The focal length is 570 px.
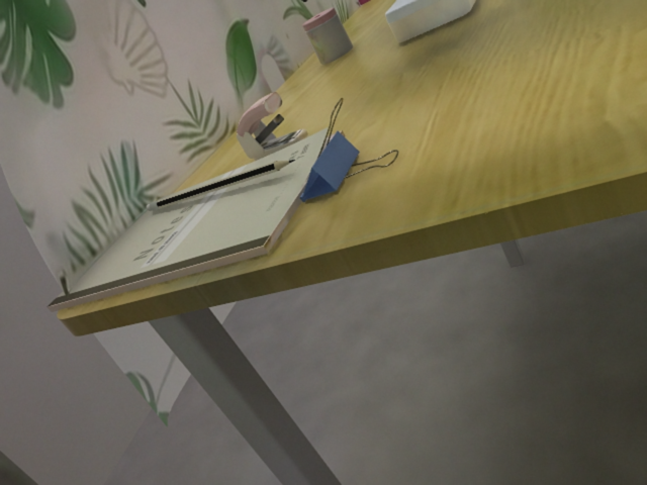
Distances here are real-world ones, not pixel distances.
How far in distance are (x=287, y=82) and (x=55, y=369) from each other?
1112mm

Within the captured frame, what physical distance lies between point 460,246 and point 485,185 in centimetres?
3.3

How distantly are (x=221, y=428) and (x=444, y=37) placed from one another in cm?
120.5

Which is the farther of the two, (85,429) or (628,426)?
(85,429)

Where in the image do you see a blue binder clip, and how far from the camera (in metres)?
(319, 181), 0.386 metres

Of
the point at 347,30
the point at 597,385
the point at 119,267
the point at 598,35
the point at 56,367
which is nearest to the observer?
the point at 598,35

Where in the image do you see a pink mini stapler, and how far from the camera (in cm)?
[259, 151], 50.5 cm

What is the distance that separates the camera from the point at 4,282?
142.6 cm

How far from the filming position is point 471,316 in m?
1.353

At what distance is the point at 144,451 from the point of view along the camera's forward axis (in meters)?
1.556

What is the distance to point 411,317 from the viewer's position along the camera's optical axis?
1462mm

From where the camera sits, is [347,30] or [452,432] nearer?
[347,30]

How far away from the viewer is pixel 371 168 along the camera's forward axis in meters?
0.366

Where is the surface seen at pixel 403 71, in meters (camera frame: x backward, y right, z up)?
(-0.524, 0.074, 0.159)

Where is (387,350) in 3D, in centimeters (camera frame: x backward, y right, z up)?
(-140.3, 15.9, -26.7)

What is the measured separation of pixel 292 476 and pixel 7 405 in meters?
1.089

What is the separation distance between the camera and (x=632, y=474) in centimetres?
87.7

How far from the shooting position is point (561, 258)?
136.8cm

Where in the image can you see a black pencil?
[159,205]

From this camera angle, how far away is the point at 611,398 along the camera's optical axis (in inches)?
39.36
